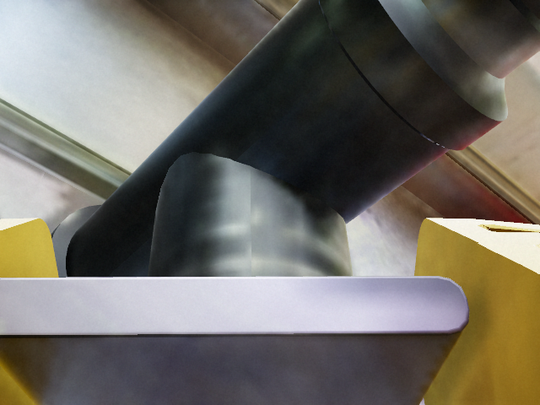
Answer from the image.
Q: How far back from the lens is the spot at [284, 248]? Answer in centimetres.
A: About 11.2 centimetres.
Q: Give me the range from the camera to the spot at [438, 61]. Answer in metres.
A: About 0.105 metres.
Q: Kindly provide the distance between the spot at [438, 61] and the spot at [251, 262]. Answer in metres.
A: Roughly 0.046 metres.
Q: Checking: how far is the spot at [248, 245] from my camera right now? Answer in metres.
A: The spot at [248, 245] sits about 0.111 metres away.
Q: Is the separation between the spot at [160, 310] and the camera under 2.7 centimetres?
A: no
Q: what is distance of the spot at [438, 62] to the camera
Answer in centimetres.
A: It's about 10.5 centimetres away.
